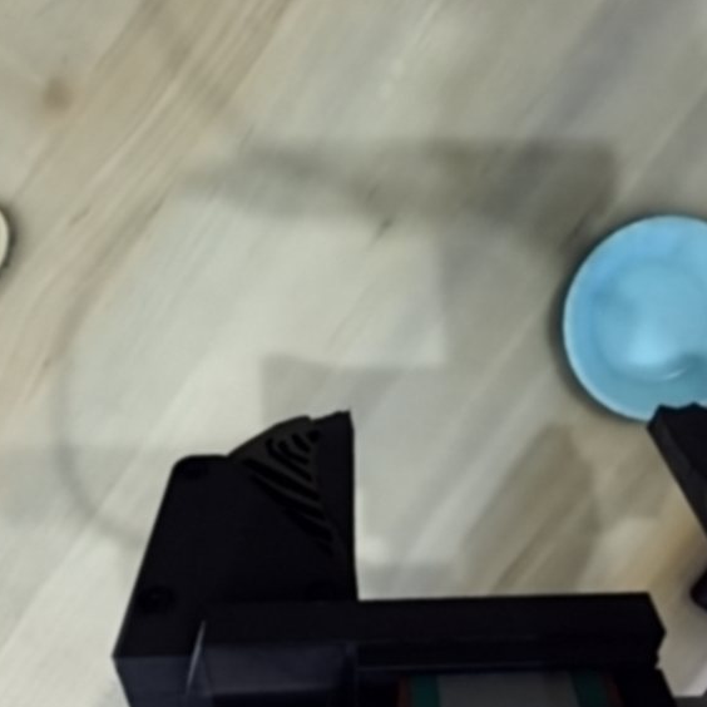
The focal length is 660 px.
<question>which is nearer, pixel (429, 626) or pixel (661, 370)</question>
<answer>pixel (429, 626)</answer>
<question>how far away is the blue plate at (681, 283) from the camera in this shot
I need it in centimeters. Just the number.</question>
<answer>25.6</answer>
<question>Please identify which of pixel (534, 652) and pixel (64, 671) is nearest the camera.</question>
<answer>pixel (534, 652)</answer>
